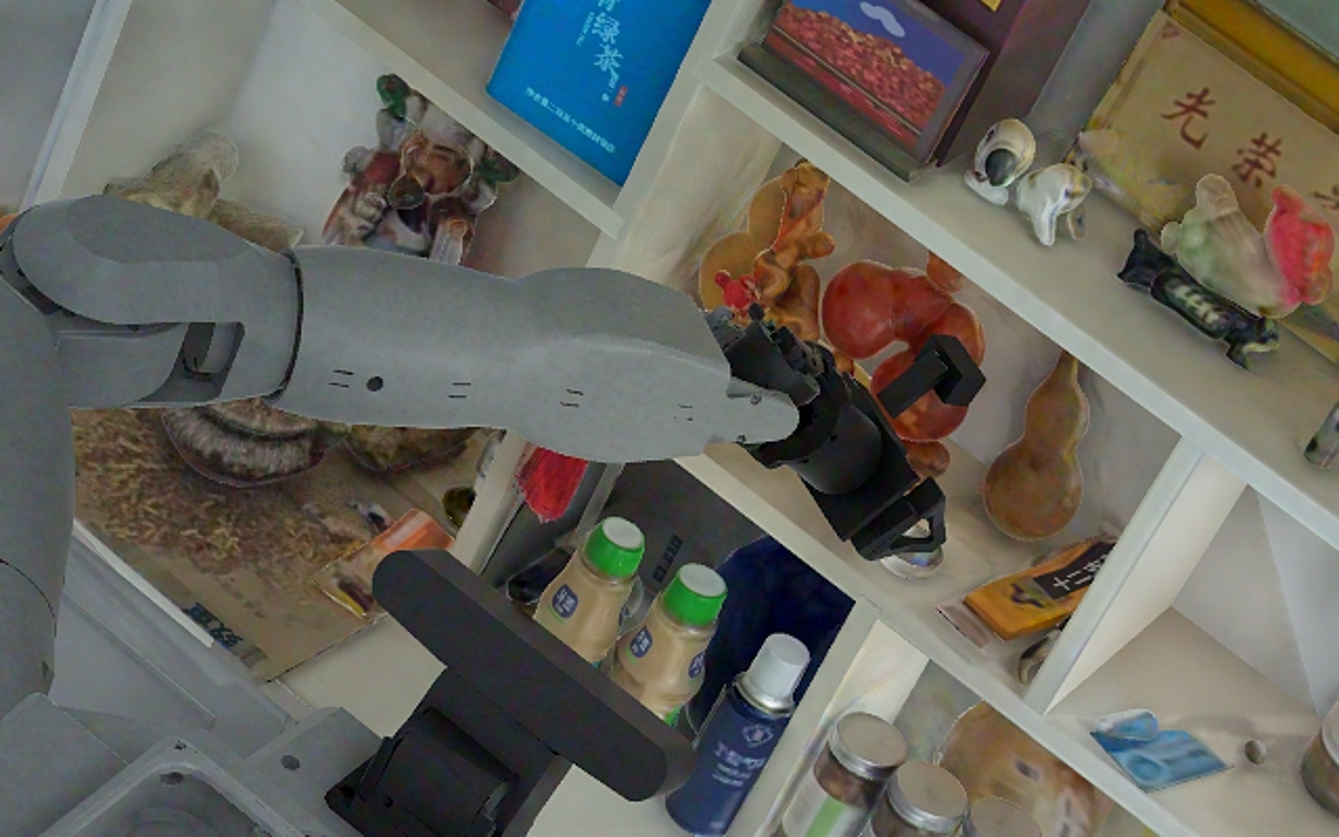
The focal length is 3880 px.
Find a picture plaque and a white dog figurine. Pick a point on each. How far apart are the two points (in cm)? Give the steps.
Picture plaque: pixel (883, 82), depth ≈ 250.5 cm
White dog figurine: pixel (1011, 143), depth ≈ 249.7 cm
Difference across the image ≈ 9.1 cm
Depth difference = 250.5 − 249.7 = 0.8 cm
Straight-line distance = √(difference across the image² + depth difference²) = √(9.1² + 0.8²) = 9.1 cm
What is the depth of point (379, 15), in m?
2.683
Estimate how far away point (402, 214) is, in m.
2.884
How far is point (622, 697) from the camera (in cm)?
184.7
